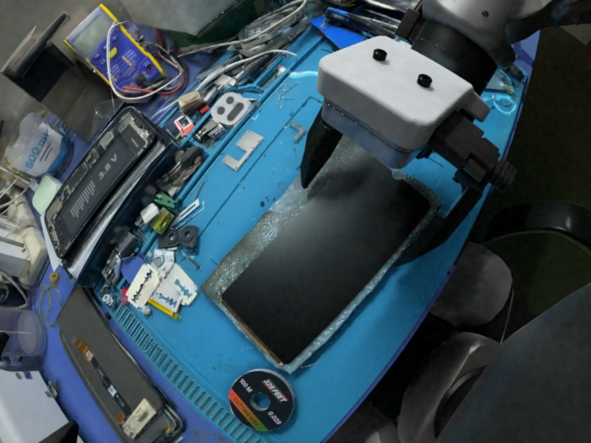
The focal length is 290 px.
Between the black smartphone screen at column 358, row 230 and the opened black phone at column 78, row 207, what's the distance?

~0.251 m.

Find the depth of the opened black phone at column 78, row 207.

~0.224 m.

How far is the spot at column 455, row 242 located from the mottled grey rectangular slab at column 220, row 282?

~0.186 m.

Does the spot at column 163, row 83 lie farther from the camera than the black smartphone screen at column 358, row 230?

Yes.

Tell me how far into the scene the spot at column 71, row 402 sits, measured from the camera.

~0.220 m.

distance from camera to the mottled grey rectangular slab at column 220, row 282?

~0.219 m.

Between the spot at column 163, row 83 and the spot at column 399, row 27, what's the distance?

~0.277 m.

